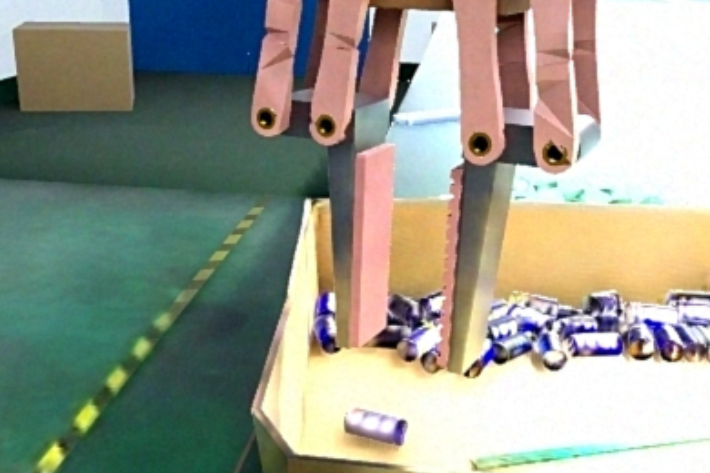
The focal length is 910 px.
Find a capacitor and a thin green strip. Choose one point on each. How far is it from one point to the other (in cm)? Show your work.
Capacitor: pixel (392, 435), depth ≈ 26.6 cm
Thin green strip: pixel (636, 446), depth ≈ 26.9 cm
Gap in the image plane ≈ 7.2 cm
Depth gap = 26.9 - 26.6 = 0.3 cm
Straight-line distance = sqrt(gap in the image plane^2 + depth gap^2) = sqrt(7.2^2 + 0.3^2) = 7.2 cm
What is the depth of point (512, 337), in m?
0.325
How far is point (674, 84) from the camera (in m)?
1.060
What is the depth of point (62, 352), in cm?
197.8
